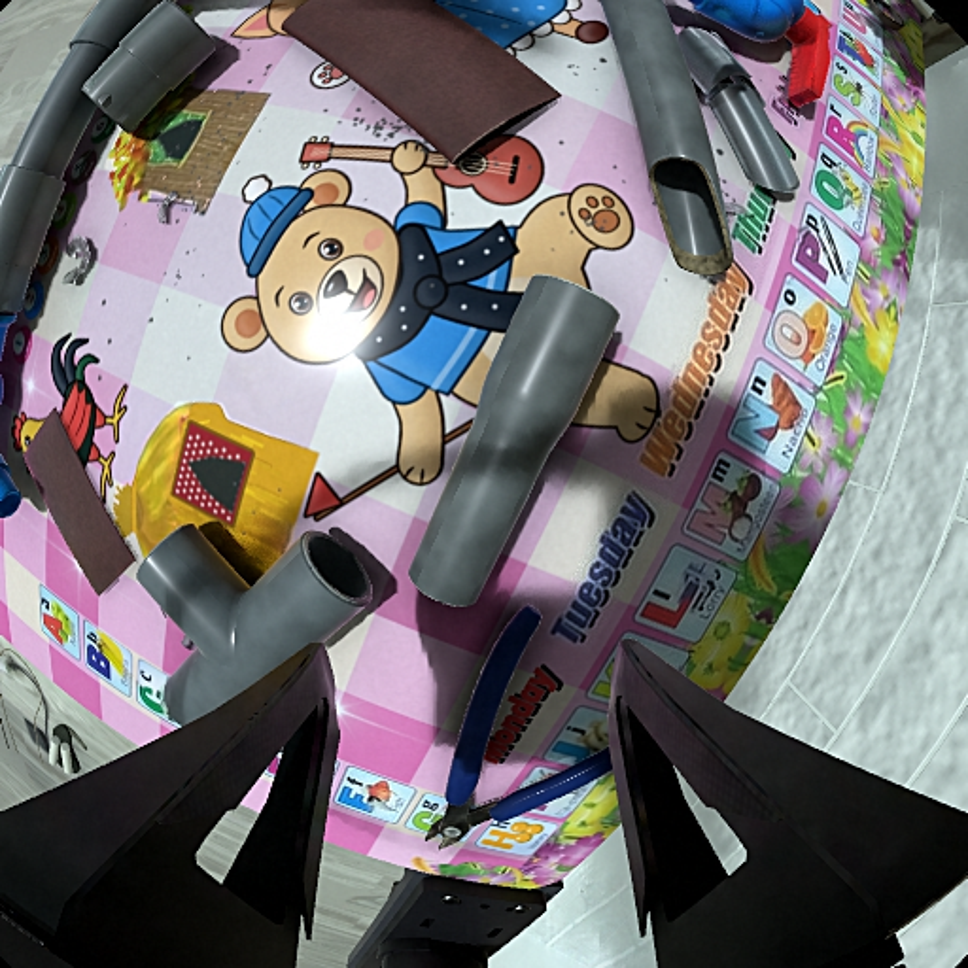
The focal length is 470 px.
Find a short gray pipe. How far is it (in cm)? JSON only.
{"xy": [524, 403], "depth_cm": 10.7}
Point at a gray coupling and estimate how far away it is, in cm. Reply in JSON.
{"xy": [167, 63], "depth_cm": 8.5}
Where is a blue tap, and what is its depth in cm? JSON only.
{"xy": [725, 14], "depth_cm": 8.5}
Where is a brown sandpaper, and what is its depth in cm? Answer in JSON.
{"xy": [426, 78], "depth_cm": 10.3}
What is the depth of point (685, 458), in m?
0.14
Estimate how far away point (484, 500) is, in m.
0.11
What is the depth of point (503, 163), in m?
0.12
